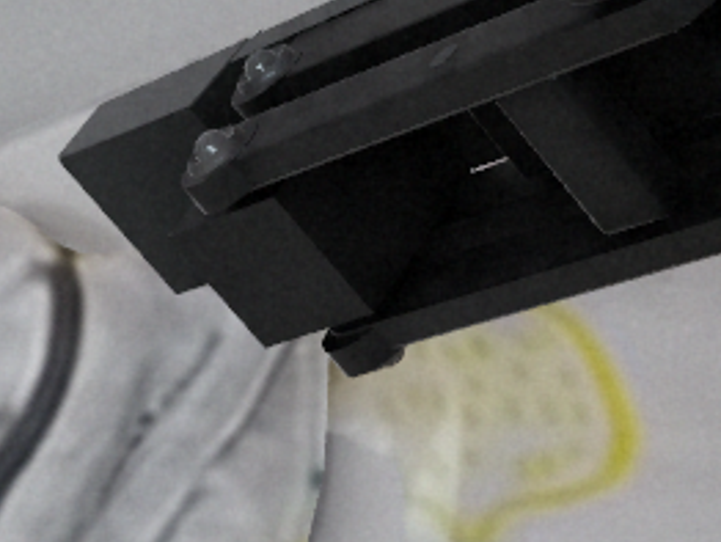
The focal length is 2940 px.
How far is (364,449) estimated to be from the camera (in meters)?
0.303

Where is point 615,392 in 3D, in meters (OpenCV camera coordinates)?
(0.026, 0.013, 0.308)

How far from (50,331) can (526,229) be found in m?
0.112

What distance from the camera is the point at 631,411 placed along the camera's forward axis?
30.6 centimetres

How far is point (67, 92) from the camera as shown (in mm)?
348

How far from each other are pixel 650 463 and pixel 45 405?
0.203ft

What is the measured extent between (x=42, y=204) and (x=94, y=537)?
53 mm

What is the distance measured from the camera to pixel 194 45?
0.353m

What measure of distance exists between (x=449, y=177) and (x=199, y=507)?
9.1 cm

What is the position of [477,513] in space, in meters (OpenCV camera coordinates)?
(0.012, 0.024, 0.297)

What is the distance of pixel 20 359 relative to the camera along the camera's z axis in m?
0.304

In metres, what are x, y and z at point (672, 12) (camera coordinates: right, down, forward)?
(0.018, -0.015, 0.169)

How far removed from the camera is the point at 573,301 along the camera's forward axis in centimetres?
31.7

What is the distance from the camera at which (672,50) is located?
7.38 inches

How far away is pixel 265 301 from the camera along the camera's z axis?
20.6 centimetres

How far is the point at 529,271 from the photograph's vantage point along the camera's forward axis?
191mm
